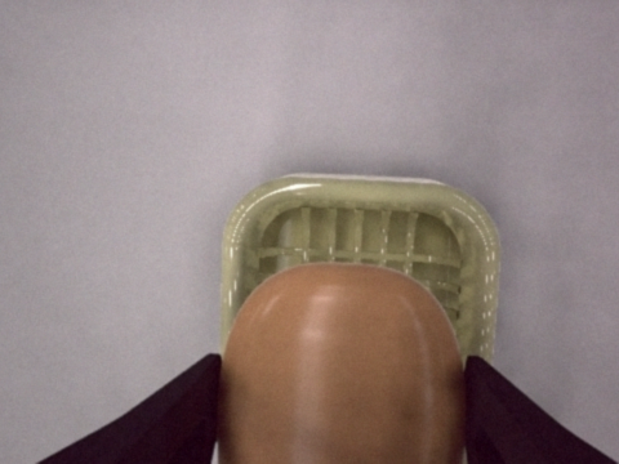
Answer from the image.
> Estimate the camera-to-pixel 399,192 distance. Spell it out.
Fourteen centimetres
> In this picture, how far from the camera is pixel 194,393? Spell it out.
Nine centimetres
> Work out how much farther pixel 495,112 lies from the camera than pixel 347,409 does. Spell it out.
Six centimetres
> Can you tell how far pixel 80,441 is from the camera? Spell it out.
Seven centimetres
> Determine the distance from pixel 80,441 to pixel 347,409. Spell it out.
Five centimetres
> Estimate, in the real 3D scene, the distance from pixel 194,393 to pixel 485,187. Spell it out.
Twelve centimetres
